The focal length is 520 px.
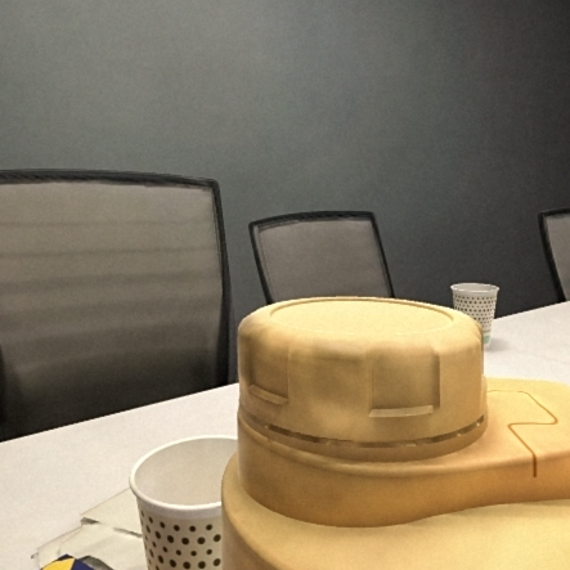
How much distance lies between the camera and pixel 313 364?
0.069m

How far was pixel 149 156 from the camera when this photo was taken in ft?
5.670

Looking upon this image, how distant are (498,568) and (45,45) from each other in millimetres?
1783

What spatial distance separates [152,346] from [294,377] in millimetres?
1165

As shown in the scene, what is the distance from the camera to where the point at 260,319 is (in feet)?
0.271

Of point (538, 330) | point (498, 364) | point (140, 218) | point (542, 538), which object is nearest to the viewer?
point (542, 538)

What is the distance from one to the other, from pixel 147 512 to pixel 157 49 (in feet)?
5.487

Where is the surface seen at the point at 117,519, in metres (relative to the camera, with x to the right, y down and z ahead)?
(-0.138, 0.196, 0.474)

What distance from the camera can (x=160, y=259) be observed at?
122.1cm

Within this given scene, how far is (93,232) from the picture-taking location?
1169 mm

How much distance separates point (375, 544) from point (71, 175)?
1.198 meters

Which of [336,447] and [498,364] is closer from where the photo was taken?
[336,447]

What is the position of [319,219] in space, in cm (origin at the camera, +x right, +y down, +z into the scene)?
(10.8, -19.7, 154.7)

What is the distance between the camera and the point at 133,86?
167.2 cm

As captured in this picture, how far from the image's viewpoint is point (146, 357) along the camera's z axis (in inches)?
46.82

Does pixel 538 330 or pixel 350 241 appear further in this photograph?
pixel 350 241

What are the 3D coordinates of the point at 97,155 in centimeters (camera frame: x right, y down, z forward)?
(-56.2, -39.9, 164.8)

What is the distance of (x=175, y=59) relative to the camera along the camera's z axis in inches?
68.01

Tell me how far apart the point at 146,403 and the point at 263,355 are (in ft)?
3.950

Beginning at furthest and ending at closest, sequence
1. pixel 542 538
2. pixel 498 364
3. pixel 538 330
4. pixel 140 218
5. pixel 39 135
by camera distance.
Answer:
pixel 39 135, pixel 140 218, pixel 538 330, pixel 498 364, pixel 542 538

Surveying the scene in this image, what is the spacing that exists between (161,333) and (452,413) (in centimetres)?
117.3

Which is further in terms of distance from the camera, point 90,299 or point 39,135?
point 39,135

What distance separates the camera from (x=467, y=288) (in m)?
1.002
